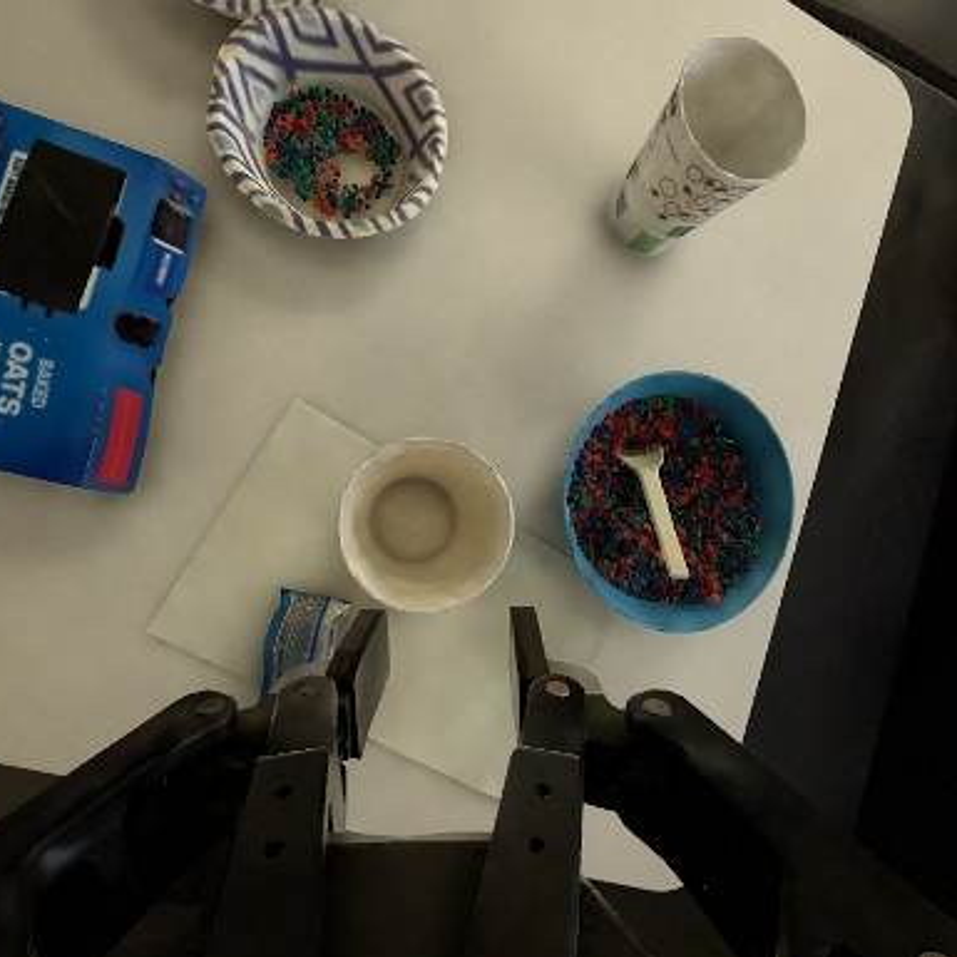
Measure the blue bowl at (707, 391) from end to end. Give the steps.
Physical span ≈ 17.6 cm
Endpoints: (621, 614), (735, 387)
Span in the image = √((735 − 621)² + (614 − 387)²) = 254 px
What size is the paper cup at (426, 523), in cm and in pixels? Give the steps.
Physical span ≈ 8.8 cm
Endpoints: (363, 587), (488, 462)
Span in the image = √((488 − 363)² + (587 − 462)²) = 177 px
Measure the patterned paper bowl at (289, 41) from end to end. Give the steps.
Physical span ≈ 14.7 cm
Endpoints: (305, 233), (349, 15)
Span in the image = √((349 − 305)² + (233 − 15)²) = 222 px
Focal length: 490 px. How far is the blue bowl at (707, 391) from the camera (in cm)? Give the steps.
Depth = focal length × physical span / span in the image = 490 × 17.6 / 254 = 34.0 cm
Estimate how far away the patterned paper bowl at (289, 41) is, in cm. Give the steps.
Depth = focal length × physical span / span in the image = 490 × 14.7 / 222 = 32.4 cm
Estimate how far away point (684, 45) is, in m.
0.410
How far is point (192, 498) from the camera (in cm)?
32.4
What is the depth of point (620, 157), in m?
0.396
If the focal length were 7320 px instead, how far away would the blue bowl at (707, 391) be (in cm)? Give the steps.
Depth = focal length × physical span / span in the image = 7320 × 17.6 / 254 = 507.2 cm
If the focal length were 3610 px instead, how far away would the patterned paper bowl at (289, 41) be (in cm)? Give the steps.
Depth = focal length × physical span / span in the image = 3610 × 14.7 / 222 = 239.0 cm
